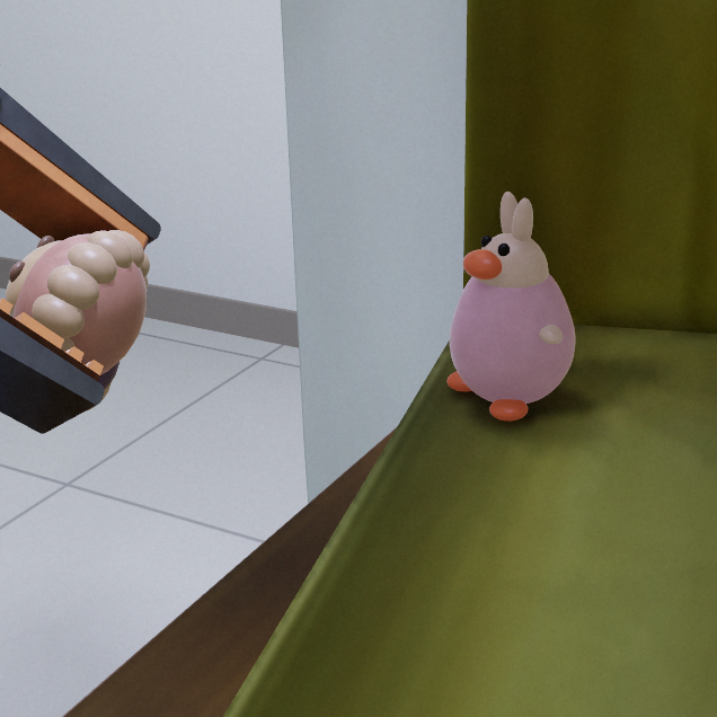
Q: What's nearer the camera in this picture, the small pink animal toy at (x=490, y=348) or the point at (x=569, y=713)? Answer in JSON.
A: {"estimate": "point at (x=569, y=713)"}
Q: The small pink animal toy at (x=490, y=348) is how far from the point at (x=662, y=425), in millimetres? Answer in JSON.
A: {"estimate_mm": 40}
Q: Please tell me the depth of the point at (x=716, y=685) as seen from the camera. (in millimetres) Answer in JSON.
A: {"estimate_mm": 180}
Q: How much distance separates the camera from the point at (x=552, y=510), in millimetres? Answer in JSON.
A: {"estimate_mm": 229}
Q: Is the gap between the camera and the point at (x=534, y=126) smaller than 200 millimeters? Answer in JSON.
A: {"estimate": false}
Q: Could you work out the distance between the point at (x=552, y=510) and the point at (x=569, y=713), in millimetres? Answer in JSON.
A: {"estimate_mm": 57}
